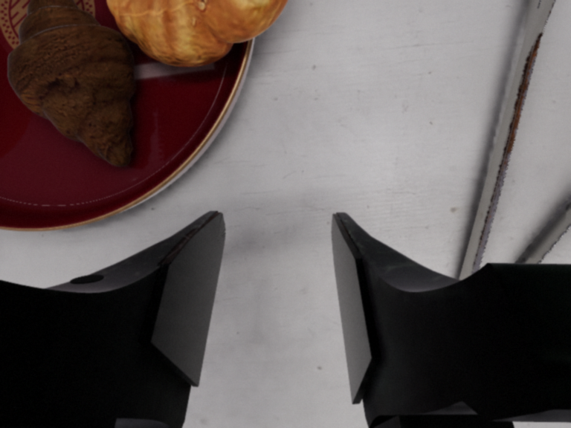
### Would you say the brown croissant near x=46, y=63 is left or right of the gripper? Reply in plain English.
The brown croissant near x=46, y=63? left.

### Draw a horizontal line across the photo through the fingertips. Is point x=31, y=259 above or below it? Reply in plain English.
Point x=31, y=259 appears below the fingertips in the photo.

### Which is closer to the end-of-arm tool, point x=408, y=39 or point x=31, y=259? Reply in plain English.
That would be point x=408, y=39.

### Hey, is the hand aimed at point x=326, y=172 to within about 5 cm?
nope

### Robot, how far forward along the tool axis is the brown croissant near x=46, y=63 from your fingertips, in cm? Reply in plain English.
Approximately 9.6 cm.

